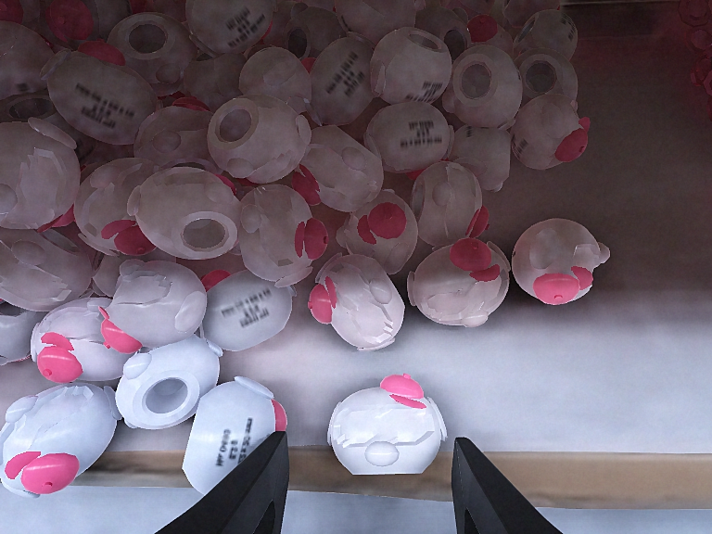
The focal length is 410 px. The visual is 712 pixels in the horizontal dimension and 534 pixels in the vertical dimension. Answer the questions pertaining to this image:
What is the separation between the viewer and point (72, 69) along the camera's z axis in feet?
0.33

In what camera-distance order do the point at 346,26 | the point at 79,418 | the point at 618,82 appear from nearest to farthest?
the point at 79,418 → the point at 346,26 → the point at 618,82

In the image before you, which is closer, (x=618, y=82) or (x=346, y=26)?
(x=346, y=26)

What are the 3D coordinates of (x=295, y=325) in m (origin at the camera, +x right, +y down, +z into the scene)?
(-0.019, 0.018, 0.126)

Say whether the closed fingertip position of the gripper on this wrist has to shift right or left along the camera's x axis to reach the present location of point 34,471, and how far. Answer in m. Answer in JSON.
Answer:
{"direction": "left", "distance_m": 0.075}

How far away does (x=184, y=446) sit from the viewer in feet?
0.36

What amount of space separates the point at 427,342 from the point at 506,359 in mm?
23

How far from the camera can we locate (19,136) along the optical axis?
8.9 centimetres

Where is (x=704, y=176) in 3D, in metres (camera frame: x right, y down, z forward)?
(0.119, -0.031, 0.141)

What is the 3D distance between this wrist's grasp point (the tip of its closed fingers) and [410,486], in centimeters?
1.7

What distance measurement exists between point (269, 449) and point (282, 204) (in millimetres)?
57

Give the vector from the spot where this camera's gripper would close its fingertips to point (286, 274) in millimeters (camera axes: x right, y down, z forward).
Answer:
(-21, -44, 4)

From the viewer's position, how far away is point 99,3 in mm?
117

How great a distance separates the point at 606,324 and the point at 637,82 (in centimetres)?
10.3

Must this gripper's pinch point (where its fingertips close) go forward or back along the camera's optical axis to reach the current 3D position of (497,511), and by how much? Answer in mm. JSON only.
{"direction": "back", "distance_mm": 34}

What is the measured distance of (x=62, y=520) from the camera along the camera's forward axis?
0.12 m

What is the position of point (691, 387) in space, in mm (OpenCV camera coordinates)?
(91, 33, 112)

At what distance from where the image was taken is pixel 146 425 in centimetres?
10.0

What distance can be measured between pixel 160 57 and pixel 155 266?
0.206 ft

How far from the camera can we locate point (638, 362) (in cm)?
11.6

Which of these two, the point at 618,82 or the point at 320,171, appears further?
the point at 618,82

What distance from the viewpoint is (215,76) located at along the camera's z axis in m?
0.12

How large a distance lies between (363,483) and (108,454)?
71 mm

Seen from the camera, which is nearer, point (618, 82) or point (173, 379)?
point (173, 379)

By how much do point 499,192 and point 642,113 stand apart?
0.07 meters

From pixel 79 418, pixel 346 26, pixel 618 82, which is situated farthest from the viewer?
pixel 618 82

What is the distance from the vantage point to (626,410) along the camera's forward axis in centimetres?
11.1
